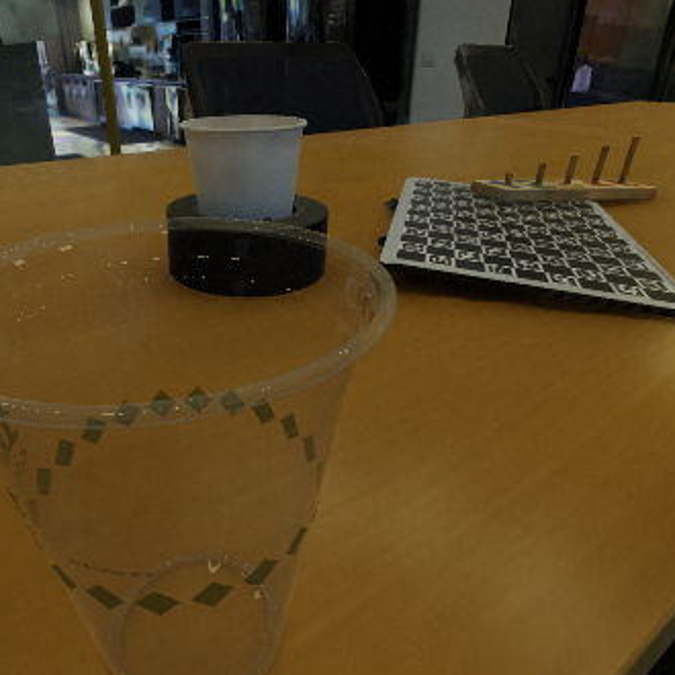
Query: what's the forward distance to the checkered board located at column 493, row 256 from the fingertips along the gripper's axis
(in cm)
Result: 33.1 cm
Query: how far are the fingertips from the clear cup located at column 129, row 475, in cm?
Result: 2.9 cm
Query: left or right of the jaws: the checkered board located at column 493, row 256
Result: right
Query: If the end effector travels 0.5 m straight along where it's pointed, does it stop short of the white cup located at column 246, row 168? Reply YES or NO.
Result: NO
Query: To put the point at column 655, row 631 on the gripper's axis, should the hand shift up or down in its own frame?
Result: down
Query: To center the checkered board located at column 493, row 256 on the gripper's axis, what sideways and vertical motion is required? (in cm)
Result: 17.0 cm to the right, then 2.4 cm up
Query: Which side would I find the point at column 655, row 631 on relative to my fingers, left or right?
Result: right
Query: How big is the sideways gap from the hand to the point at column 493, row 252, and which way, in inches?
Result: 6.8 in to the right
